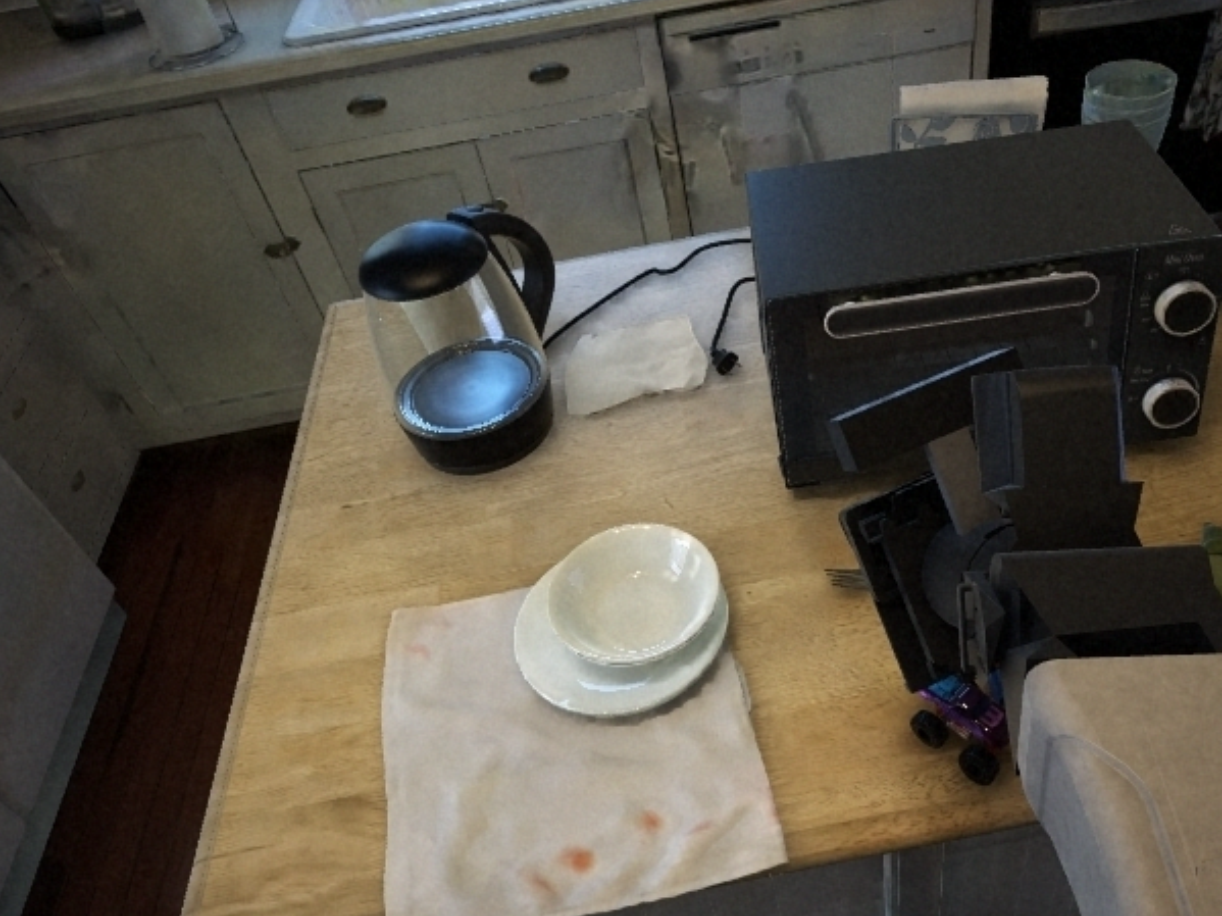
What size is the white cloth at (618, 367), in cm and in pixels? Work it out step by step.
True size ≈ 14.6 cm
Edges: (565, 380), (701, 347)
Size in the image = √((701 - 565)² + (380 - 347)²) = 140 px
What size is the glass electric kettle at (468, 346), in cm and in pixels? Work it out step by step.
True size ≈ 23.0 cm
Edges: (447, 214), (488, 462)
Size in the image = √((488 - 447)² + (462 - 214)²) = 251 px
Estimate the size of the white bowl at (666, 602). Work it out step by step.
True size ≈ 13.6 cm
Edges: (546, 593), (717, 593)
Size in the image = 717 - 546 = 171 px
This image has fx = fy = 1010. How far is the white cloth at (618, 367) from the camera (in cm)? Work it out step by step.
Distance = focal length × true size / size in the image = 1010 × 14.6 / 140 = 105.3 cm
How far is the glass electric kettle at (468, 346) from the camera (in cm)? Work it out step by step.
Distance = focal length × true size / size in the image = 1010 × 23.0 / 251 = 92.5 cm
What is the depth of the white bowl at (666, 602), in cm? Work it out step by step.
Distance = focal length × true size / size in the image = 1010 × 13.6 / 171 = 80.3 cm
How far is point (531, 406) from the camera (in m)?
0.96
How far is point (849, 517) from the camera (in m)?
0.50
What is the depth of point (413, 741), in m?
0.77
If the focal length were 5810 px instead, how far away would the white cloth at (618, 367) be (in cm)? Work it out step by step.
Distance = focal length × true size / size in the image = 5810 × 14.6 / 140 = 605.9 cm
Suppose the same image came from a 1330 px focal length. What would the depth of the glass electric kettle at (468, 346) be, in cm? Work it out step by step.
Distance = focal length × true size / size in the image = 1330 × 23.0 / 251 = 121.9 cm
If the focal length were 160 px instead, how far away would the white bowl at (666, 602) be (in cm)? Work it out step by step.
Distance = focal length × true size / size in the image = 160 × 13.6 / 171 = 12.7 cm
